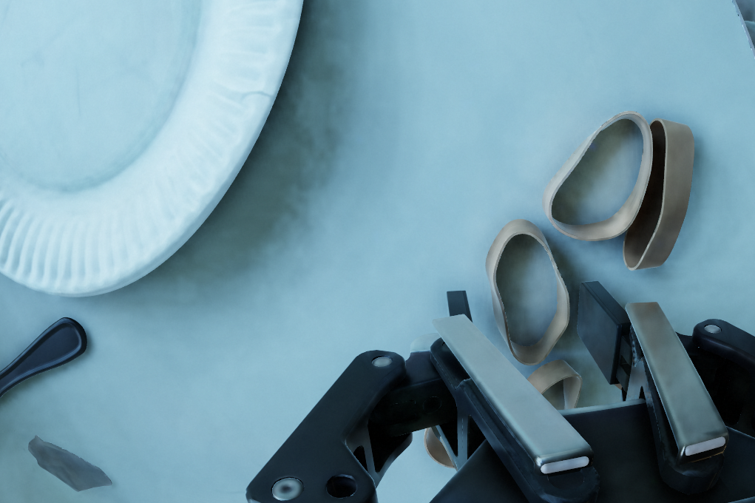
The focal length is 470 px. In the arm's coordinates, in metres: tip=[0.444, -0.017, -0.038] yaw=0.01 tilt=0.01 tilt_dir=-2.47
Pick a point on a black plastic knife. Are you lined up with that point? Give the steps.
Black plastic knife: at (56, 348)
Where the gripper would land: (518, 301)
Offset right in the image ≈ -0.223 m
Offset up in the image ≈ -0.020 m
Image right, in the arm's axes = (cos(yaw), sin(yaw)) = (cos(0.01), sin(0.01)) = (1.000, 0.010)
Image up, in the arm's axes = (-sin(yaw), cos(yaw)) = (-0.010, 1.000)
Move = offset right × image right + offset up × image up = -0.223 × (1.000, 0.010) + (-0.020) × (-0.010, 1.000) = (-0.223, -0.022) m
New position = tip + move = (0.444, -0.017) + (-0.223, -0.022) = (0.221, -0.039) m
Distance to move = √((-0.223)² + (-0.022)²) = 0.224 m
Lined up (within 0.02 m)? 0.224 ≥ 0.02, so no
